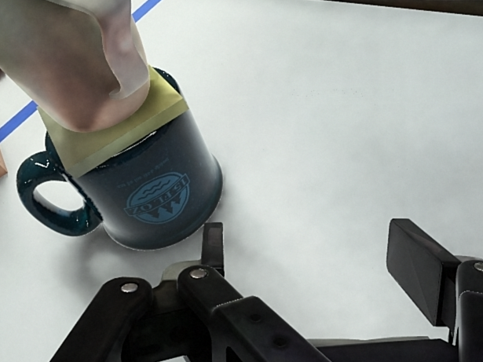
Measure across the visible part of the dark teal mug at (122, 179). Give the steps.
Physical span ≈ 12.8 cm
Opposite edges: (45, 226), (200, 134)
Span in the image = √((200 − 45)² + (226 − 134)²) = 180 px
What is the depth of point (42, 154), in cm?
28.2
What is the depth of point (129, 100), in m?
0.236
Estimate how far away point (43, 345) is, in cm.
28.7
